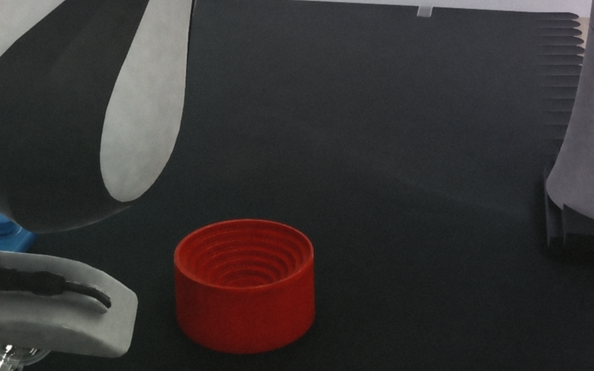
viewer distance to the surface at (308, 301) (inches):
25.9
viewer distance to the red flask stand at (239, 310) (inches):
24.7
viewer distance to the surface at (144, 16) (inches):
14.0
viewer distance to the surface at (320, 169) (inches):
35.3
